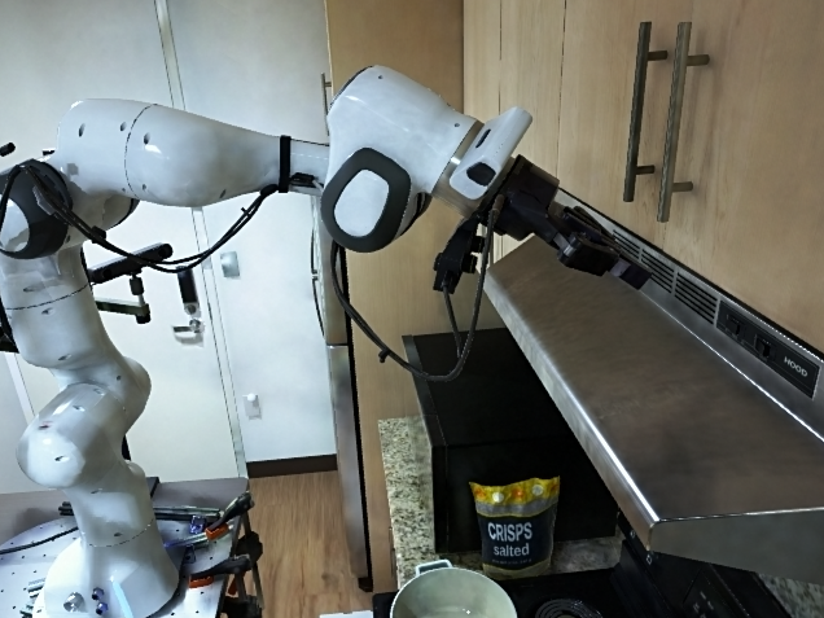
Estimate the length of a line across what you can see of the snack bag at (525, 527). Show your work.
Actual span ≈ 17.6 cm
Endpoints: (480, 531), (552, 526)
Apparent span = √((552 − 480)² + (531 − 526)²) = 72 px
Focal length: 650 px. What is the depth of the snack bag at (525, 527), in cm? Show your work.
Distance from the camera = focal length × actual span / apparent span = 650 × 17.6 / 72 = 158.9 cm
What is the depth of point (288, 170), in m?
0.77
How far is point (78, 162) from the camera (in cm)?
71.4
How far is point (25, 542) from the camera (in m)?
1.23
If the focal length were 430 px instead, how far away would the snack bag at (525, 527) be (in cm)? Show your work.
Distance from the camera = focal length × actual span / apparent span = 430 × 17.6 / 72 = 105.1 cm
